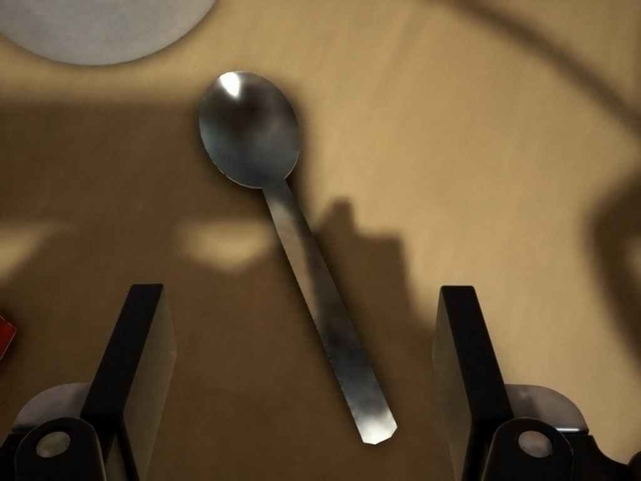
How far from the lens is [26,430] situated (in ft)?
0.338

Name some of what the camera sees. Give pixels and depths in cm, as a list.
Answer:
- teaspoon (244, 151): 23.3 cm

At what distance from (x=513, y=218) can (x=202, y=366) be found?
127 mm

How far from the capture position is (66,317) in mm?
224

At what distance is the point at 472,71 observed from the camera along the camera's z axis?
0.245 meters

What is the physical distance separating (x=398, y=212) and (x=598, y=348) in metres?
0.087

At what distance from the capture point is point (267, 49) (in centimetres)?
24.4

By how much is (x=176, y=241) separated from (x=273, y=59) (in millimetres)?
80

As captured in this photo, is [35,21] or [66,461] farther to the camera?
[35,21]

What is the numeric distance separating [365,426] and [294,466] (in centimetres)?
2.8

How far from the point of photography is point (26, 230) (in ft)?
0.751

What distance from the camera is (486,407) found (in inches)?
4.07

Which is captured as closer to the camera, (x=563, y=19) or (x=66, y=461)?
(x=66, y=461)

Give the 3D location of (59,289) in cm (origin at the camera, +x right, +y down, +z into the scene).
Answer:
(-9.5, 1.8, 22.5)

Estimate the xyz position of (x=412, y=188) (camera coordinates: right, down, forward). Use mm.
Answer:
(35, -20, 235)

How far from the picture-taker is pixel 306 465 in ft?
0.710

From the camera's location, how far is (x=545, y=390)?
0.109 m

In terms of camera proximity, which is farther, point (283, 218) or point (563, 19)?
point (563, 19)
